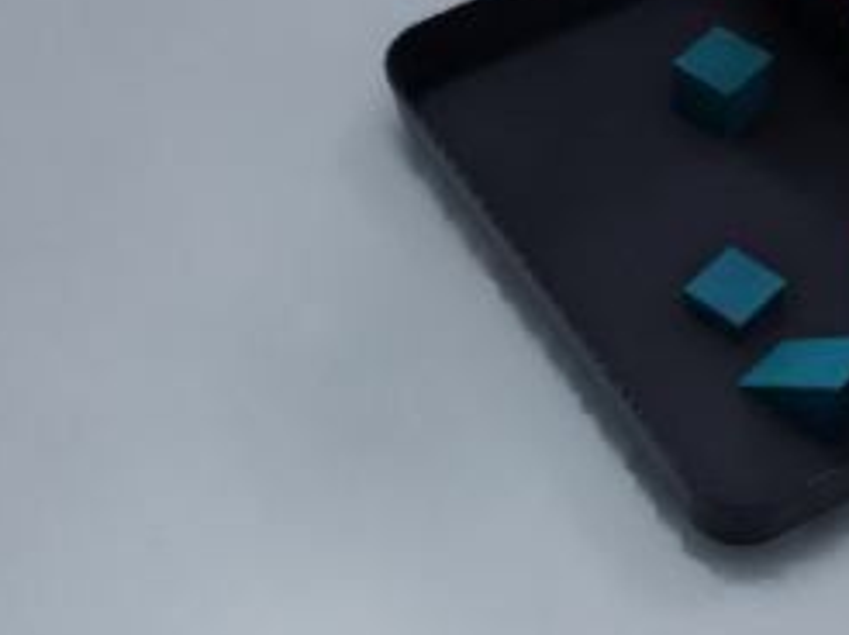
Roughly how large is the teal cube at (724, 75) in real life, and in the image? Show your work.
True size: about 4.0 cm
Opposite edges: (696, 123), (745, 41)
Size in the image = sqrt((745 - 696)^2 + (123 - 41)^2) = 96 px
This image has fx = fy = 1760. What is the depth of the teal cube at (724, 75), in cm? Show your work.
Distance = focal length * true size / size in the image = 1760 * 4.0 / 96 = 73.3 cm
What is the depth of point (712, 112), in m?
0.738
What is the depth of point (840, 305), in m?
0.688
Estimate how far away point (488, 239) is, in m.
0.719
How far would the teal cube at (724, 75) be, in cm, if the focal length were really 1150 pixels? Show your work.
Distance = focal length * true size / size in the image = 1150 * 4.0 / 96 = 47.9 cm
